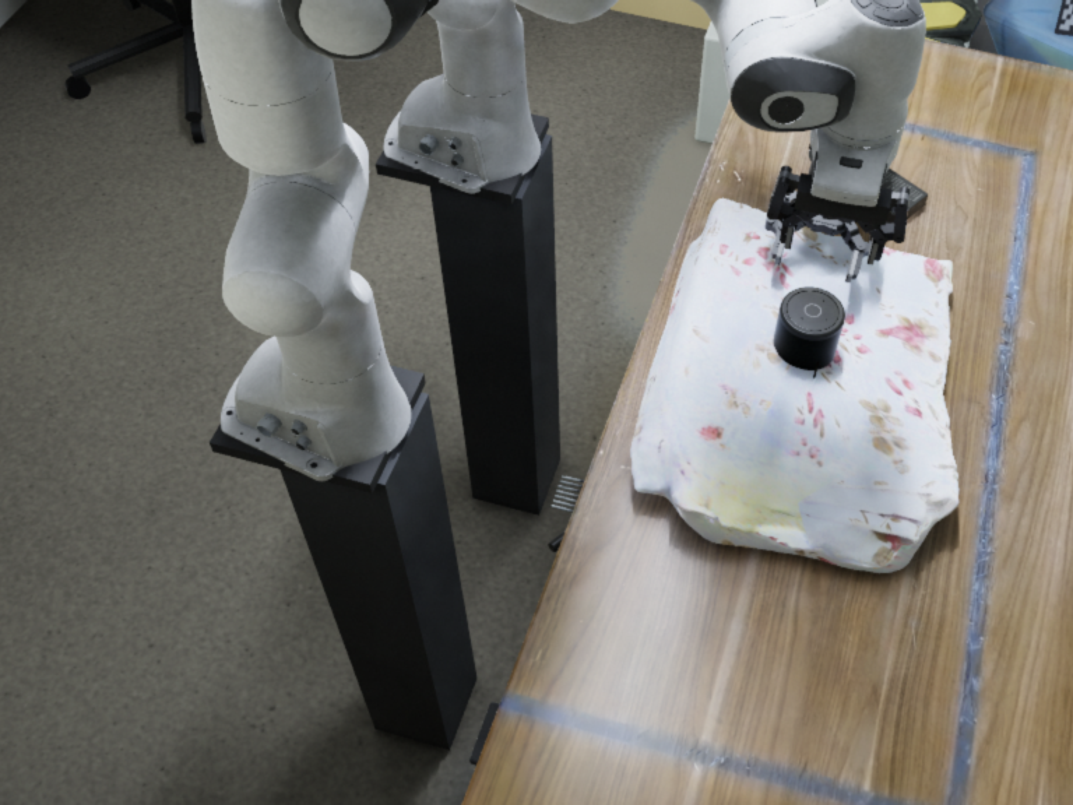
true width of the black speaker ... 0.08 m
the black speaker camera distance ... 1.45 m
